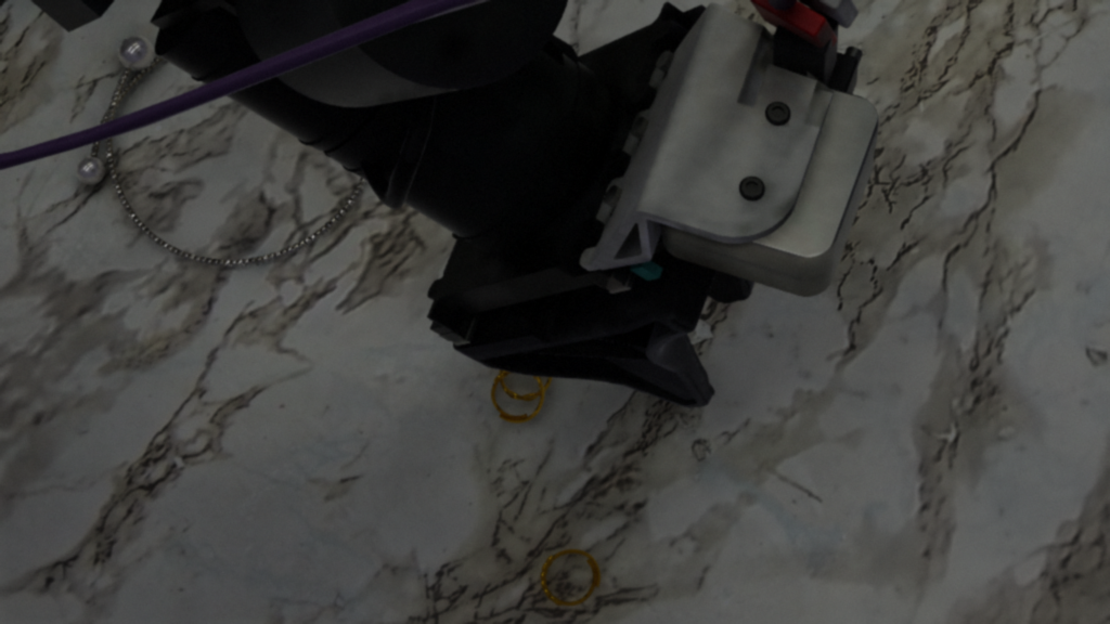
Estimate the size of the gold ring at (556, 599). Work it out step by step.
True size ≈ 2.0 cm
Edge pixels: (539, 577), (600, 577)
Size in the image = 600 - 539 = 61 px
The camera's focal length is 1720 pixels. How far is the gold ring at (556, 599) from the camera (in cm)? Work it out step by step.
Distance = focal length * true size / size in the image = 1720 * 2.0 / 61 = 56.4 cm
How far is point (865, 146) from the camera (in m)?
0.38
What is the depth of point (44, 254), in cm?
65.1
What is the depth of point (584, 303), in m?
0.46
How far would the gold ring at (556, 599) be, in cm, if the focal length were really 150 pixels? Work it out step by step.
Distance = focal length * true size / size in the image = 150 * 2.0 / 61 = 4.9 cm
